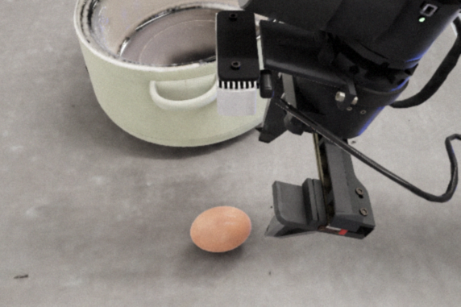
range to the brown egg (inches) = 19.9
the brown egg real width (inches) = 2.2
